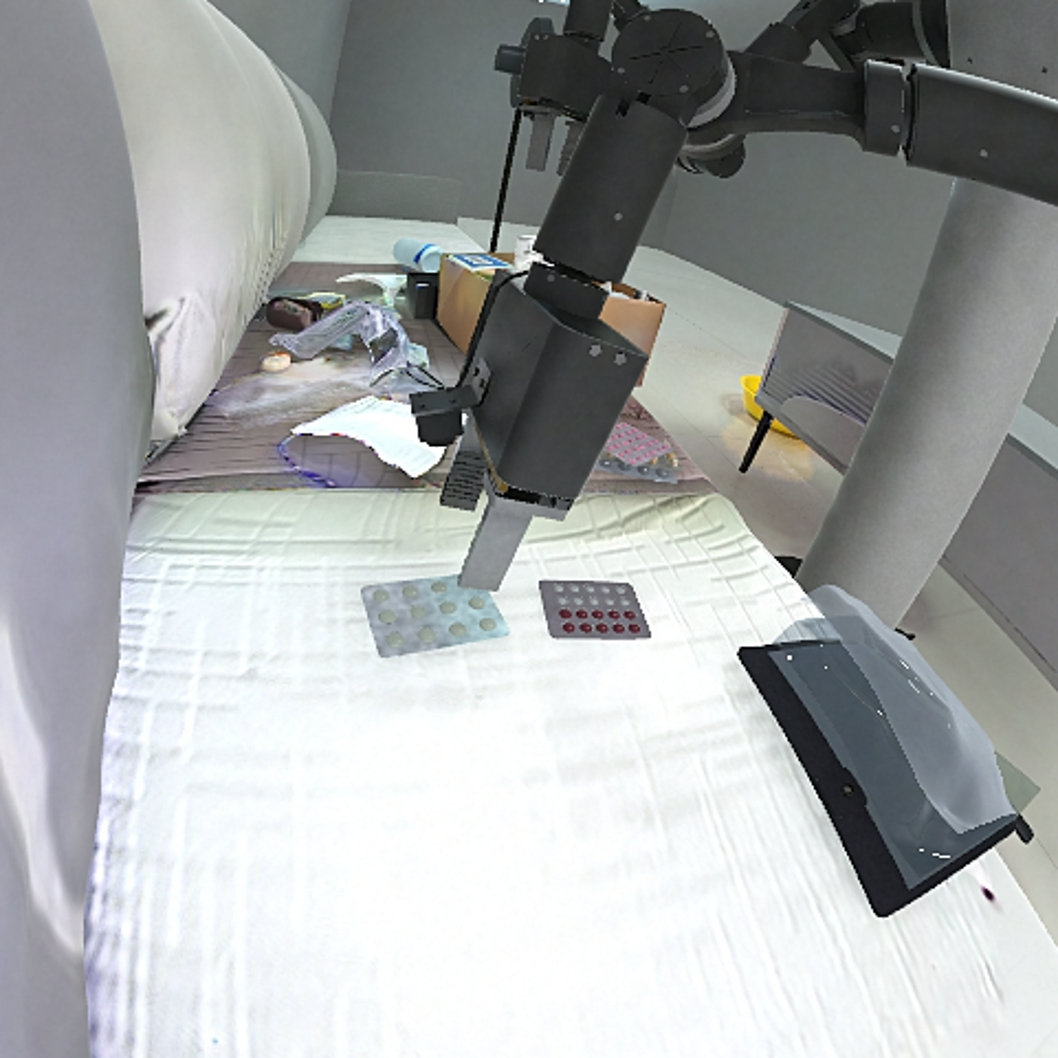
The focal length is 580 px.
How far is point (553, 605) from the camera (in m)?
0.349
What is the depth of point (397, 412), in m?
0.490
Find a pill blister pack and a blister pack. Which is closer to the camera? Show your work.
Pill blister pack: pixel (597, 601), depth: about 35.6 cm
Blister pack: pixel (447, 621), depth: about 32.0 cm
Depths: 32.0 < 35.6
Closer to the camera: blister pack
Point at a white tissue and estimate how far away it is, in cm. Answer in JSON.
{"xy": [397, 423], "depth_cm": 47.0}
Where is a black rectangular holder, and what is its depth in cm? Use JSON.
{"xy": [931, 757], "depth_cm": 22.7}
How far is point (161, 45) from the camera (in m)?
0.218
